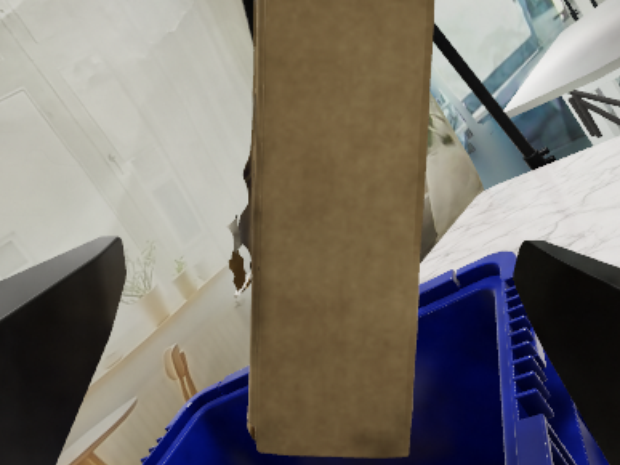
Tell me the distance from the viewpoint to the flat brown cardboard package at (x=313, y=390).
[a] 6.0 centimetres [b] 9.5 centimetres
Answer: b
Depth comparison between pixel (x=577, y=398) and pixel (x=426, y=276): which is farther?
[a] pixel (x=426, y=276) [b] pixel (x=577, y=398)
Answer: a
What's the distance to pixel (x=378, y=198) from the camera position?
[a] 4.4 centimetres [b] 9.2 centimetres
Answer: b
